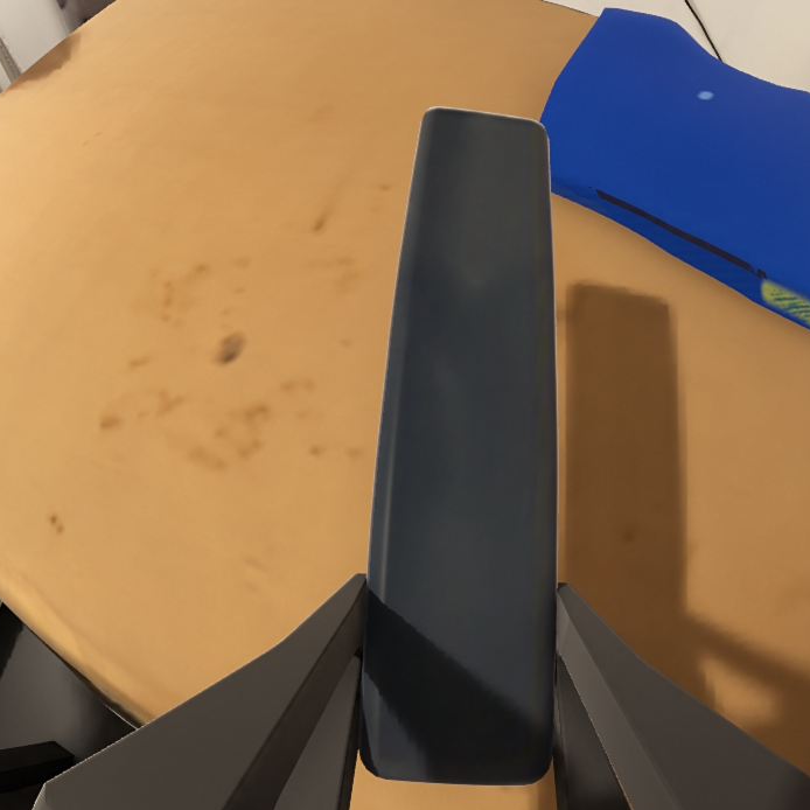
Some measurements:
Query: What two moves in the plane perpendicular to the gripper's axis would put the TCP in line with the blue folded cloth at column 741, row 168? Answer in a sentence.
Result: The gripper should go 12.4 cm to the right and 9.4 cm up.
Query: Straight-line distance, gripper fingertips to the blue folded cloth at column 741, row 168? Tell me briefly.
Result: Looks like 22.5 cm.
